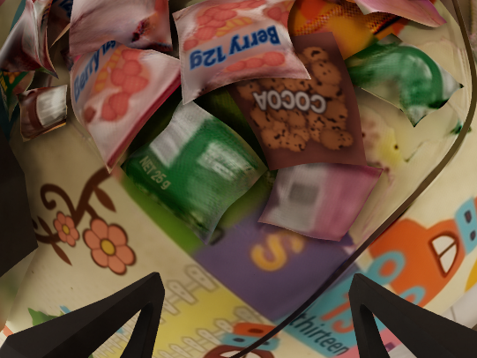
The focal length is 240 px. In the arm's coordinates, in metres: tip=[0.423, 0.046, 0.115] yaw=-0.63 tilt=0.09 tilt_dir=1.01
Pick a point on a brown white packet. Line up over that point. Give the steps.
Brown white packet: pixel (41, 108)
Going straight down, the gripper lands at: (259, 207)
Offset right in the picture ≈ -0.194 m
Offset up in the picture ≈ 0.106 m
Picture right, in the arm's axes = (cos(yaw), sin(yaw)) = (cos(-0.63), sin(-0.63)) = (0.808, -0.589)
Picture up, in the arm's axes = (-sin(yaw), cos(yaw)) = (0.589, 0.808)
Move = offset right × picture right + offset up × picture up = -0.194 × (0.808, -0.589) + 0.106 × (0.589, 0.808) = (-0.094, 0.200) m
Target = tip + move = (0.423, 0.046) + (-0.094, 0.200) = (0.329, 0.246) m
Length of the move = √((-0.094)² + 0.200²) = 0.221 m
Lined up before moving (within 0.02 m)? 0.221 ≥ 0.02, so no
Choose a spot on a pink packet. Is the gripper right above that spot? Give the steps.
Pink packet: pixel (222, 40)
Going straight down, the gripper lands at: (259, 207)
Offset right in the picture ≈ -0.022 m
Offset up in the picture ≈ 0.127 m
Picture right, in the arm's axes = (cos(yaw), sin(yaw)) = (cos(-0.63), sin(-0.63)) = (0.808, -0.589)
Picture up, in the arm's axes = (-sin(yaw), cos(yaw)) = (0.589, 0.808)
Move = offset right × picture right + offset up × picture up = -0.022 × (0.808, -0.589) + 0.127 × (0.589, 0.808) = (0.057, 0.116) m
Target = tip + move = (0.423, 0.046) + (0.057, 0.116) = (0.480, 0.162) m
Length of the move = √(0.057² + 0.116²) = 0.129 m
Lined up (within 0.02 m)? 0.129 ≥ 0.02, so no
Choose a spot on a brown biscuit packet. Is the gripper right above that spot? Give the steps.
Brown biscuit packet: pixel (306, 114)
Going straight down, the gripper lands at: (259, 207)
Offset right in the picture ≈ 0.031 m
Offset up in the picture ≈ 0.077 m
Picture right, in the arm's axes = (cos(yaw), sin(yaw)) = (cos(-0.63), sin(-0.63)) = (0.808, -0.589)
Picture up, in the arm's axes = (-sin(yaw), cos(yaw)) = (0.589, 0.808)
Move = offset right × picture right + offset up × picture up = 0.031 × (0.808, -0.589) + 0.077 × (0.589, 0.808) = (0.070, 0.044) m
Target = tip + move = (0.423, 0.046) + (0.070, 0.044) = (0.493, 0.090) m
Length of the move = √(0.070² + 0.044²) = 0.083 m
Lined up (within 0.02 m)? 0.083 ≥ 0.02, so no
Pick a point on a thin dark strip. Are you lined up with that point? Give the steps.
Thin dark strip: pixel (473, 69)
Going straight down, the gripper lands at: (259, 207)
Offset right in the picture ≈ 0.179 m
Offset up in the picture ≈ 0.137 m
Picture right, in the arm's axes = (cos(yaw), sin(yaw)) = (cos(-0.63), sin(-0.63)) = (0.808, -0.589)
Picture up, in the arm's axes = (-sin(yaw), cos(yaw)) = (0.589, 0.808)
Move = offset right × picture right + offset up × picture up = 0.179 × (0.808, -0.589) + 0.137 × (0.589, 0.808) = (0.225, 0.005) m
Target = tip + move = (0.423, 0.046) + (0.225, 0.005) = (0.648, 0.051) m
Length of the move = √(0.225² + 0.005²) = 0.225 m
Lined up (within 0.02 m)? 0.225 ≥ 0.02, so no
